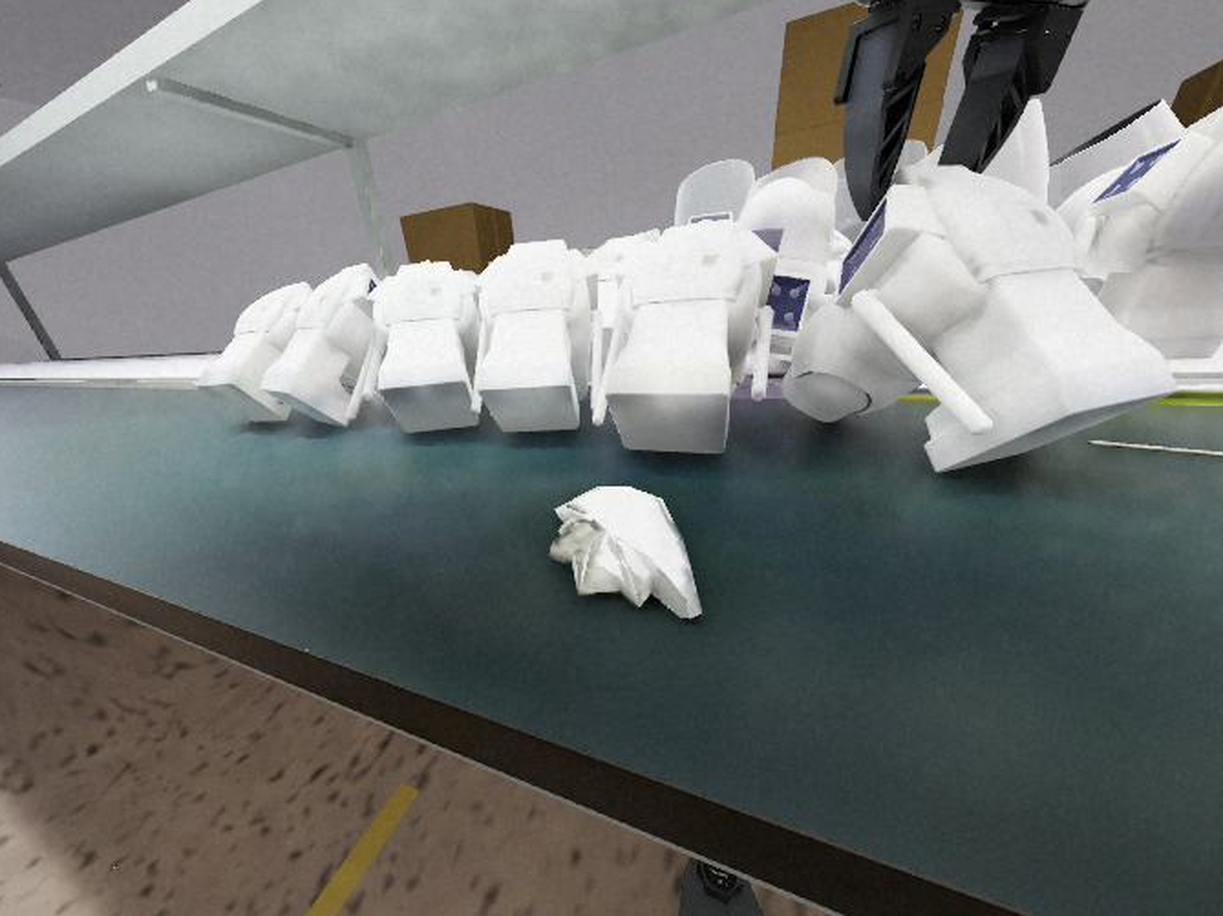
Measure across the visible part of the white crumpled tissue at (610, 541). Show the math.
Actual size ≈ 6.6 cm
Endpoints: (558, 530), (687, 559)
Size in pixels = √((687 - 558)² + (559 - 530)²) = 132 px
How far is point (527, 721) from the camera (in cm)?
12.3
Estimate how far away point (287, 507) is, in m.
0.280
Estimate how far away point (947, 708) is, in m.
0.116
